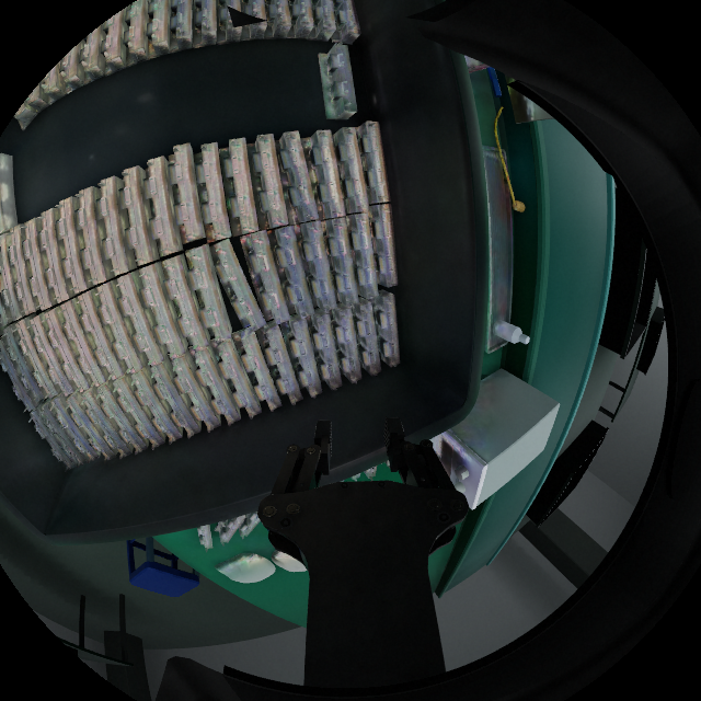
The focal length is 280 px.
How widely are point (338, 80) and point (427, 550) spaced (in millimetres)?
352

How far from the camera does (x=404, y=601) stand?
0.218ft

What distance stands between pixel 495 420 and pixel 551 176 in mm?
436

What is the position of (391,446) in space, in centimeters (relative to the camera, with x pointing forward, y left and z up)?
(14.8, -2.3, -5.2)

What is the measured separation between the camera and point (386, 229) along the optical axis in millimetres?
260

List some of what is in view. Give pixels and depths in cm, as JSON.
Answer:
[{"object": "small white bottle", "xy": [510, 331], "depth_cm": 42.7}]

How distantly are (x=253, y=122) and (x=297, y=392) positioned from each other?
11.08 inches

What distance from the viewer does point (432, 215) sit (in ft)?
0.725

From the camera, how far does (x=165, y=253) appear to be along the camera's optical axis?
0.192 meters

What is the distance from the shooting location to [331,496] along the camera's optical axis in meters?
0.110

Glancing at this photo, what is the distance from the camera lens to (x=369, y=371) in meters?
0.329

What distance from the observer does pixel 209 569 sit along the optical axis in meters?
0.432

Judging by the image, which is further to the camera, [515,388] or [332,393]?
[515,388]

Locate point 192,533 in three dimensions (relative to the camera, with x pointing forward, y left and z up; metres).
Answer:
(0.376, 0.283, -0.329)

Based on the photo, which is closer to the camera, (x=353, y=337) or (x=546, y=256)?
(x=353, y=337)

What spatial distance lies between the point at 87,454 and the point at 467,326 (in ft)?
1.407

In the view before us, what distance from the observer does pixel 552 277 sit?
16.91 inches
